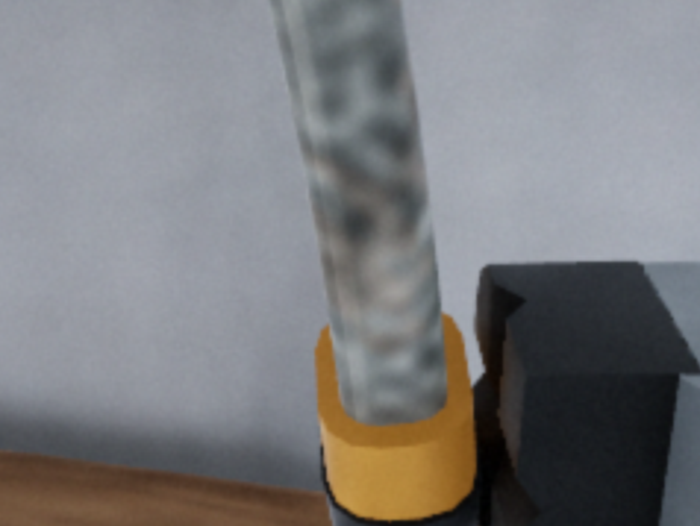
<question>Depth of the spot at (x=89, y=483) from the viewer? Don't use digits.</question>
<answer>One hundred seventy-nine millimetres</answer>
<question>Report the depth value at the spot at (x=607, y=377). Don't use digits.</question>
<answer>Seventy-nine millimetres</answer>
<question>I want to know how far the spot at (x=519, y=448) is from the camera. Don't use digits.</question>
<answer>Eighty-one millimetres</answer>
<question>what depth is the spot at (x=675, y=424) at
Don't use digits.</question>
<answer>Eighty millimetres</answer>
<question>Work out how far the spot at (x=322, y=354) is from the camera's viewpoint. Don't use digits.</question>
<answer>Ninety-one millimetres</answer>
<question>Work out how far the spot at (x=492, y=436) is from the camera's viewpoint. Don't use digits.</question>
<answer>Ninety-three millimetres</answer>
